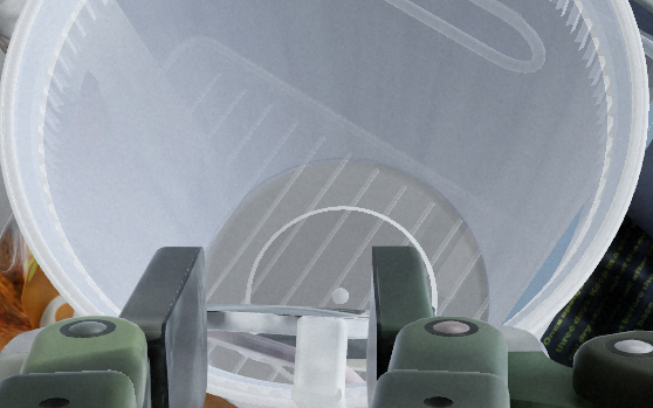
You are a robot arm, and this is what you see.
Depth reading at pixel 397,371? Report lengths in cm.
11.4
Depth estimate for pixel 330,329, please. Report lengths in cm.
20.7
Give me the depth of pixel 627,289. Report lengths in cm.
36.8
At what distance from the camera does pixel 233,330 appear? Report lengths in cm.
21.4
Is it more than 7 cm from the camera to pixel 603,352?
yes
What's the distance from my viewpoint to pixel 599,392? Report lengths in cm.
12.6
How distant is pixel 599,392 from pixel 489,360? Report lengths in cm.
1.1
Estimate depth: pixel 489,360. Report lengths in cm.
12.7
